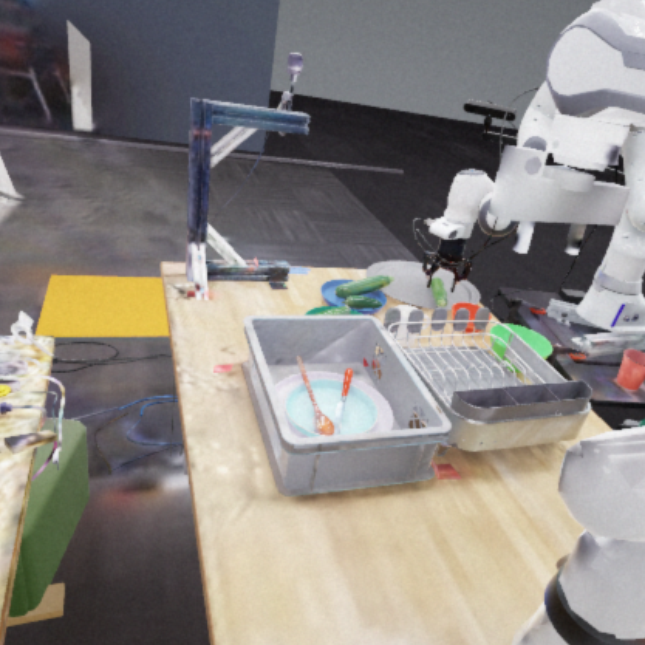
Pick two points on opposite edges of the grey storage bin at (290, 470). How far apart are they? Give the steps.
Real size ≈ 33.1 cm
Edge pixels: (253, 408), (426, 387)
Size in pixels = √((426 − 253)² + (408 − 387)²) = 174 px
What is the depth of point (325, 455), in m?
0.92
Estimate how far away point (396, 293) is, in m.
1.70
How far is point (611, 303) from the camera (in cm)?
156.2
